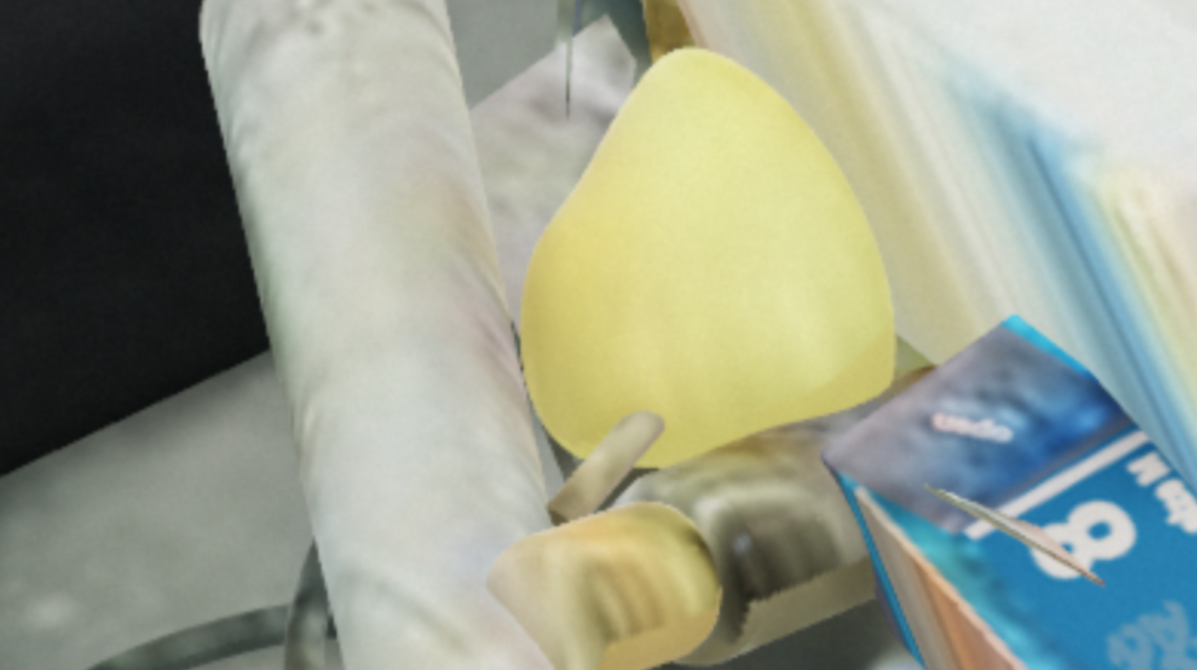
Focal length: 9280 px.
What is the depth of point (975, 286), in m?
1.620
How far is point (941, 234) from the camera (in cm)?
161.9
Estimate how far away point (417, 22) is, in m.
1.666
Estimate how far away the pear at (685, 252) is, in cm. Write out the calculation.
Real span ~ 6.2 cm
Edges: (520, 306), (857, 198)
Span in the image = sqrt((857 - 520)**2 + (306 - 198)**2) = 354 px
Distance from the camera = focal length * real span / span in the image = 9280 * 6.2 / 354 = 162.5 cm
